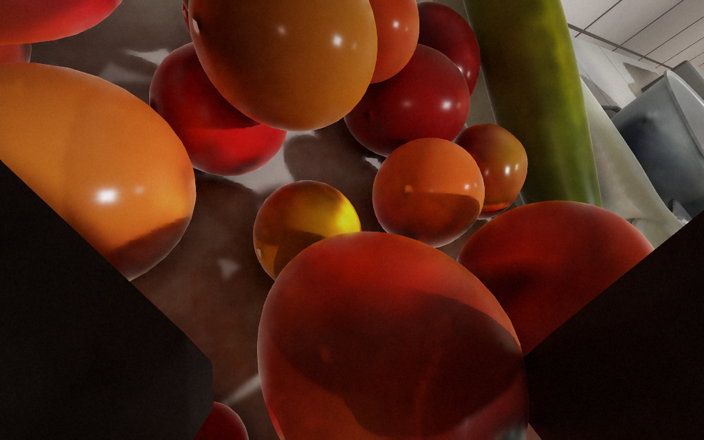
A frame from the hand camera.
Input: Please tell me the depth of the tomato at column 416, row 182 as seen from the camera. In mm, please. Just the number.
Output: 185
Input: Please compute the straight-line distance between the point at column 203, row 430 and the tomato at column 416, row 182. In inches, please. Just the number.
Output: 5.3
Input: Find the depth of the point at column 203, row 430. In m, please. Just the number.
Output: 0.110
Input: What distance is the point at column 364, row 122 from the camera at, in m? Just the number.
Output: 0.220
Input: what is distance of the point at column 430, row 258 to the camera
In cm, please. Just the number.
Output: 9.1
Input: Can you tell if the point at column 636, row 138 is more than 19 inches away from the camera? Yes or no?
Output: yes
